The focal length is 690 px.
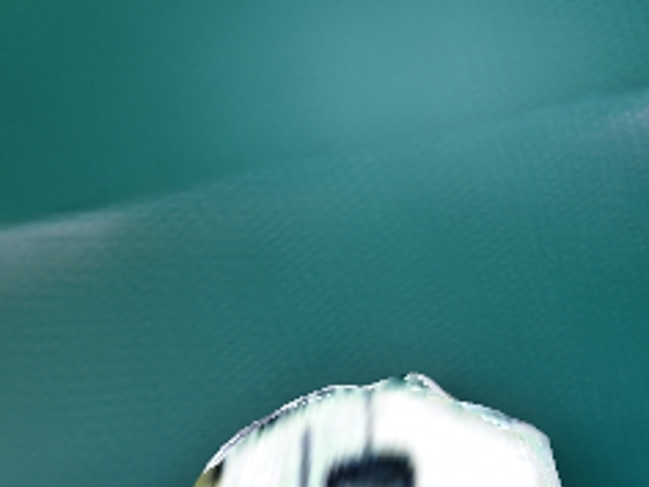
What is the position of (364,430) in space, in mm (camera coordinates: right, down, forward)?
(7, 30, 112)

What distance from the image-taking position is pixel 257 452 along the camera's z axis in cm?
11.6

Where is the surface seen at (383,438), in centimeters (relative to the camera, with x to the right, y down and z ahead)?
(1.0, 3.2, 11.1)

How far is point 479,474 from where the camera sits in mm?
107

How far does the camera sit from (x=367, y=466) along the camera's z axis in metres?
0.109

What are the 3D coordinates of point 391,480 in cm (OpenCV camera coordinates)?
(1.1, 3.7, 10.7)

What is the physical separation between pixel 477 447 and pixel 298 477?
0.093ft

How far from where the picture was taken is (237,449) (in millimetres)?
117

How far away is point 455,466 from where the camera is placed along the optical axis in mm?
108

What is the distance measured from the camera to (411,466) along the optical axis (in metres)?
0.108

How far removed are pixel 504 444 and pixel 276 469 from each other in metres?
0.036

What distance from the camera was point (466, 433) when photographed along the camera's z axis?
11.1cm

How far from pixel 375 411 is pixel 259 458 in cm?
2.0

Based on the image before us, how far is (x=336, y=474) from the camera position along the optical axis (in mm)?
109

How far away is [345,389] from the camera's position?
116 mm
